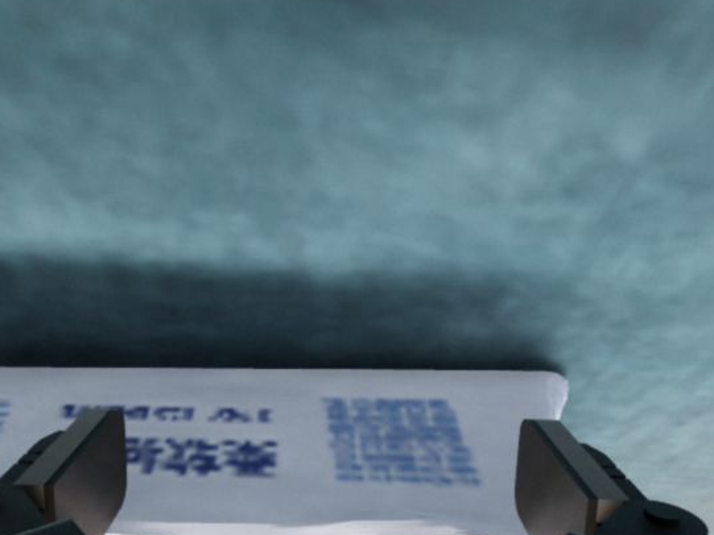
Comparing how far pixel [422, 389] and pixel [327, 510] are from the camera, the nearer is pixel [327, 510].
The difference in camera distance, pixel [450, 438] minus pixel [264, 509], is 3 centimetres.
A string stretched from pixel [450, 438] to pixel [152, 481] would measure 8 centimetres.
From where the picture was taken, pixel [152, 481] is about 16 centimetres away.
The camera is separated from pixel [269, 518] by 16 centimetres.
Looking through the camera, pixel [0, 531] is about 9 centimetres away.
Pixel [0, 531] lies at a distance from pixel [269, 518] of about 8 centimetres.
